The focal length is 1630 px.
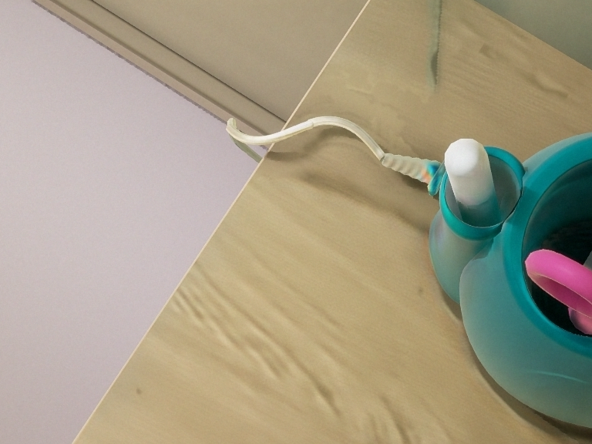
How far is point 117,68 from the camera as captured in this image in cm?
140.4

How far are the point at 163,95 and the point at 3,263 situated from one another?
7.76 inches

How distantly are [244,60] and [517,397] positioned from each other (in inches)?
22.00

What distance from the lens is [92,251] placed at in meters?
1.38

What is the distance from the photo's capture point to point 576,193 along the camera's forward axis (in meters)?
0.54

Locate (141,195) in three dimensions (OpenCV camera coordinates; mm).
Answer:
(-131, -23, 1383)

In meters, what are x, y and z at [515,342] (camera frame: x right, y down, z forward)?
(0.069, 0.038, 0.512)

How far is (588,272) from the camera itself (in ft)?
1.40

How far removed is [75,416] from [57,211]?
6.88 inches

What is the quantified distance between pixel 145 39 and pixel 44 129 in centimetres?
17.2

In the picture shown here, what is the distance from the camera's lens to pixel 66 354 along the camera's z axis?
136.7 centimetres

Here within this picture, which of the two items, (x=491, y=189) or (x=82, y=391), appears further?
(x=82, y=391)

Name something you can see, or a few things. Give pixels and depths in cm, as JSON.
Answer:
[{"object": "white power cord", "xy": [423, 172], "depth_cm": 60.6}, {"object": "white pen", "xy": [469, 178], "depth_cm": 47.1}]

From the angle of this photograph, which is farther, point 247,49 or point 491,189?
point 247,49

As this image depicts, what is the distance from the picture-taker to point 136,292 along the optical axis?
1.37 m

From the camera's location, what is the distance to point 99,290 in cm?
137.3

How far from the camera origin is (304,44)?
0.92 meters

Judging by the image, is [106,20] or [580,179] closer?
[580,179]
